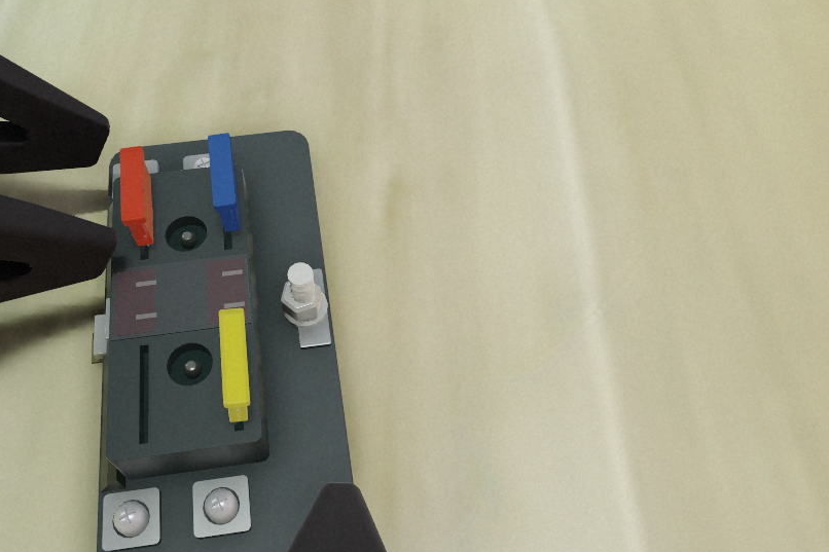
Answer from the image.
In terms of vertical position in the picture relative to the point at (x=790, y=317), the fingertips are further down.
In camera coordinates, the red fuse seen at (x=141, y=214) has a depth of 14.9 cm.
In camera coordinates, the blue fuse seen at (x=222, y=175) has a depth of 15.4 cm.
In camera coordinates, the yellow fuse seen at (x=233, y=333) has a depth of 13.7 cm.
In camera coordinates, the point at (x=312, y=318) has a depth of 16.3 cm.
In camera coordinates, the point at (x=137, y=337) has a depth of 14.9 cm.
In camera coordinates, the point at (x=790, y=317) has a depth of 17.2 cm.
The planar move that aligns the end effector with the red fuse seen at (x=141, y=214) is 3.9 cm left and 2.2 cm up.
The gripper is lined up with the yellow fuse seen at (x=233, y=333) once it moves 1.9 cm left and 0.8 cm up.
